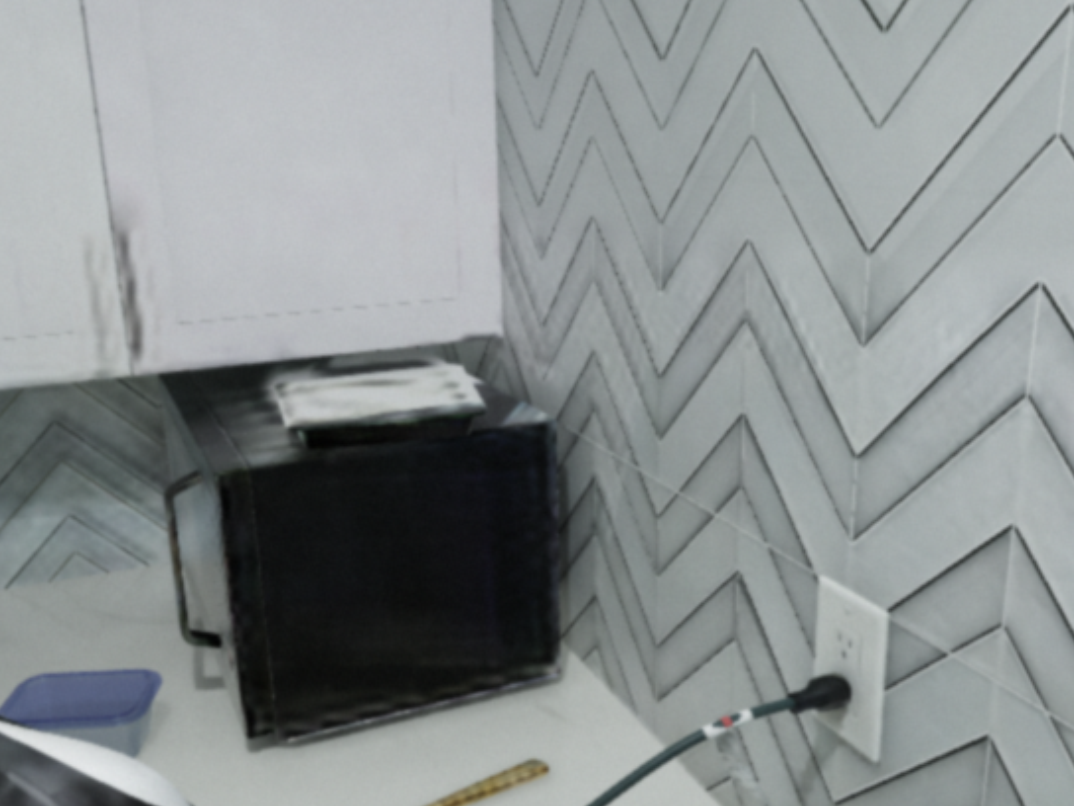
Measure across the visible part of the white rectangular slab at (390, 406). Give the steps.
Real span ≈ 21.6 cm
Edges: (282, 418), (481, 397)
Span in the image = √((481 − 282)² + (418 − 397)²) = 200 px
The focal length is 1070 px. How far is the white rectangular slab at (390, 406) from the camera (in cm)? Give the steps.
Distance from the camera = focal length × real span / span in the image = 1070 × 21.6 / 200 = 115.6 cm
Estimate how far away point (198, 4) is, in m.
1.22
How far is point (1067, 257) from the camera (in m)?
0.59
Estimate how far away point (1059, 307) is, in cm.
60.2
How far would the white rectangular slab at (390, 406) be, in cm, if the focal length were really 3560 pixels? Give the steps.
Distance from the camera = focal length × real span / span in the image = 3560 × 21.6 / 200 = 384.5 cm
